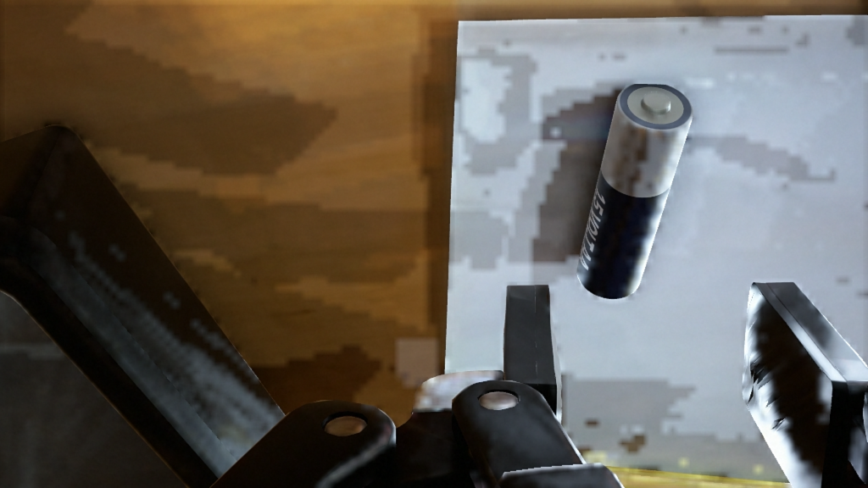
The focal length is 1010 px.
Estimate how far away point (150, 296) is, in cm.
20.3
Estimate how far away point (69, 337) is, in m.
0.164
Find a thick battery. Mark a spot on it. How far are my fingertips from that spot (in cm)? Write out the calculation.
Where the fingertips would meet: at (640, 338), depth ≈ 16.7 cm
Thick battery: at (643, 130), depth ≈ 18.1 cm
Forward = object depth - fingertip depth = 18.1 - 16.7 = 1.4 cm
Right of the fingertips ≈ 0.3 cm
Down from the fingertips ≈ -3.6 cm
Total distance = sqrt(forward^2 + right^2 + down^2) = sqrt(1.4^2 + 0.3^2 + (-3.6)^2) = 3.9 cm
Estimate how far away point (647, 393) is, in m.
0.269
